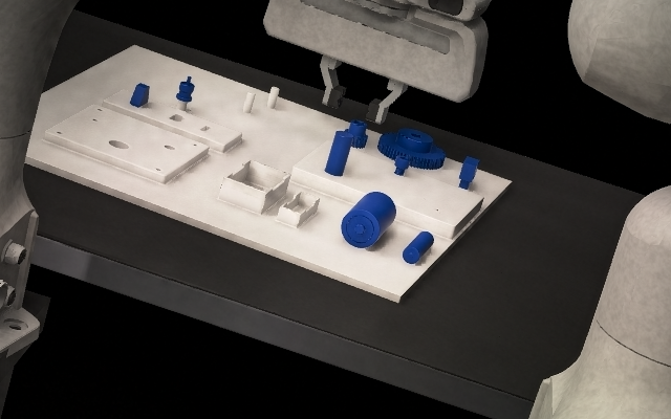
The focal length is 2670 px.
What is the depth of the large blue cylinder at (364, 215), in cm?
220.3
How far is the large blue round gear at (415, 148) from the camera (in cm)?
247.4
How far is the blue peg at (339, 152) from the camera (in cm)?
230.6
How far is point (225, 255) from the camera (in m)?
2.097
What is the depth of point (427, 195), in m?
2.306
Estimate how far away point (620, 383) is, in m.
1.688
